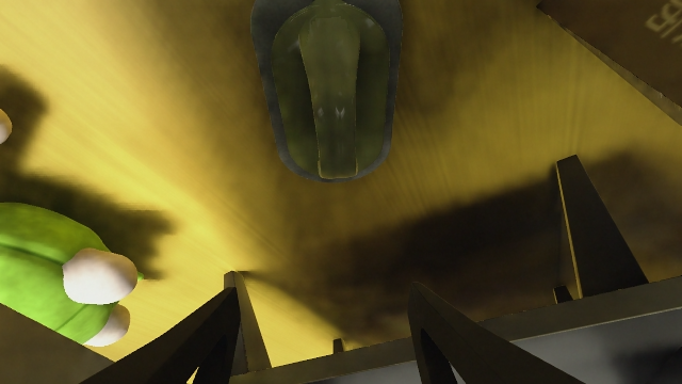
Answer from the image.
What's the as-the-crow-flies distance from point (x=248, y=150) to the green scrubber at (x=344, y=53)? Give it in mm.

118

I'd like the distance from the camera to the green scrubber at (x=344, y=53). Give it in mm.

154

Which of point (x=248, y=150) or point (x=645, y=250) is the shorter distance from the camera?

point (x=248, y=150)

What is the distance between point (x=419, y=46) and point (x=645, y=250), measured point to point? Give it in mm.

408

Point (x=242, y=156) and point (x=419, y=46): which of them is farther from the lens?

point (x=242, y=156)

